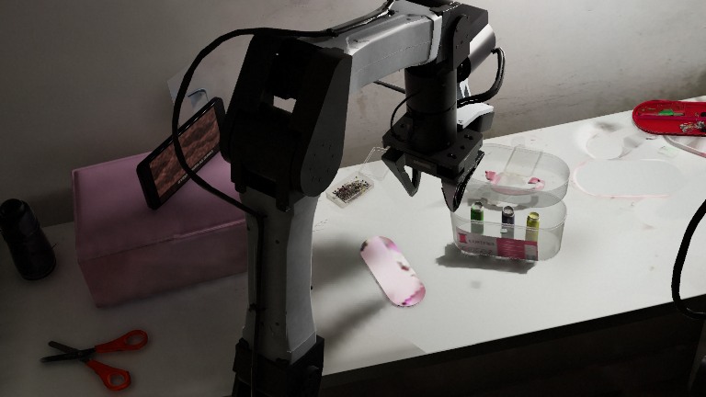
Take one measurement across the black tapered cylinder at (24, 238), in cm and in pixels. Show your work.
Physical size ~ 4.9 cm
Edge pixels: (7, 246), (43, 231)
Size in the image = sqrt((43 - 7)**2 + (246 - 231)**2) = 39 px
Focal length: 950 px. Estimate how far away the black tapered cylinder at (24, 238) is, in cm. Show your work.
Depth = focal length * physical size / size in the image = 950 * 4.9 / 39 = 119.4 cm
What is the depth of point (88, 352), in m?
1.18
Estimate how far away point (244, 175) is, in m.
0.85
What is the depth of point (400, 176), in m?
1.14
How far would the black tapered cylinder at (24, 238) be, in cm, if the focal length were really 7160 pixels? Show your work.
Depth = focal length * physical size / size in the image = 7160 * 4.9 / 39 = 899.6 cm
